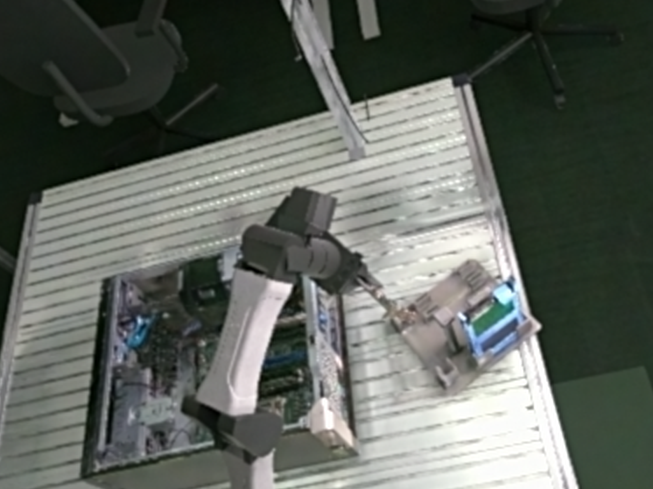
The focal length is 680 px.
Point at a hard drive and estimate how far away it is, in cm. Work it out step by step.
Position in the image: (484, 335)
Endpoints: (469, 339), (519, 301)
Apparent size = sqrt((519 - 469)^2 + (339 - 301)^2) = 63 px
Physical size ≈ 11.5 cm
Distance = focal length * physical size / apparent size = 680 * 11.5 / 63 = 124.1 cm
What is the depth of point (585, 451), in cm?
197.0
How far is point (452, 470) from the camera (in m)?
1.22
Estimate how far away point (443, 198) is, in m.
1.50
